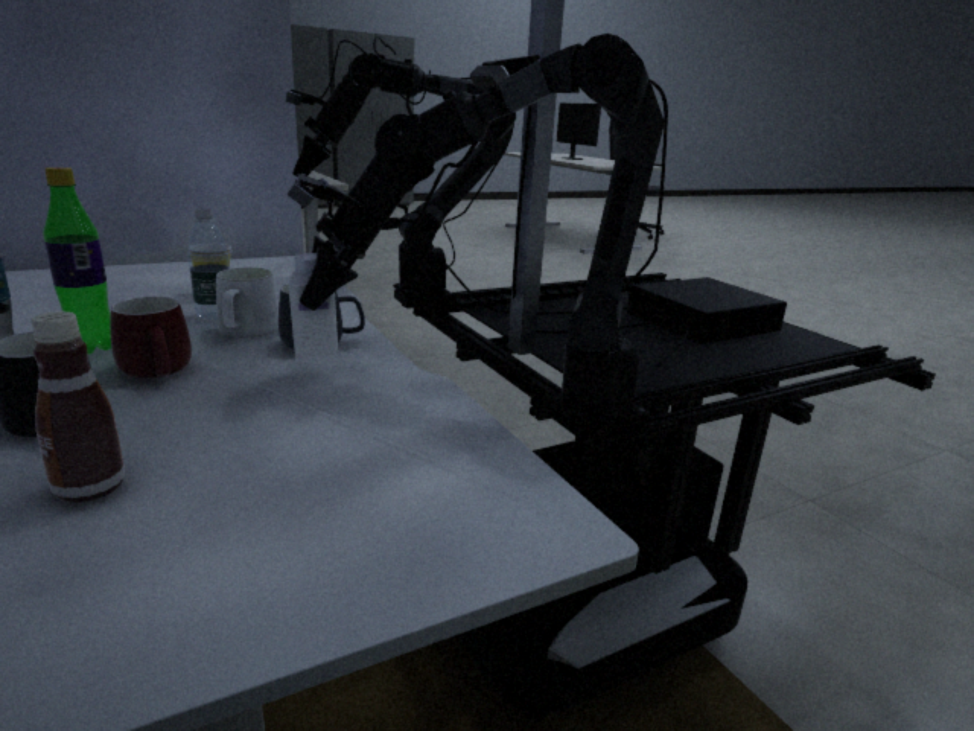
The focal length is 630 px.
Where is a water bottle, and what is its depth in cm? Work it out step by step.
Position in the image: (201, 255)
Edge pixels: (208, 209), (208, 319)
Span in pixels = 319 - 209 = 110 px
Physical span ≈ 17.6 cm
Depth = focal length * physical span / span in pixels = 630 * 17.6 / 110 = 100.8 cm
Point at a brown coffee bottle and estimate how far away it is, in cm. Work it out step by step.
Position in the image: (61, 419)
Edge pixels: (59, 342), (90, 500)
Span in pixels = sqrt((90 - 59)^2 + (500 - 342)^2) = 161 px
Physical span ≈ 14.3 cm
Depth = focal length * physical span / span in pixels = 630 * 14.3 / 161 = 56.0 cm
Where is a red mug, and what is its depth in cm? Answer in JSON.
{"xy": [146, 334], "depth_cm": 78.2}
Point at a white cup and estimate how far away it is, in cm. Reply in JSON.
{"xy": [239, 297], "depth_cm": 94.2}
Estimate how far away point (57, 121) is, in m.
1.223
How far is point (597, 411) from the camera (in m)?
0.811
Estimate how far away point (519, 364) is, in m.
1.092
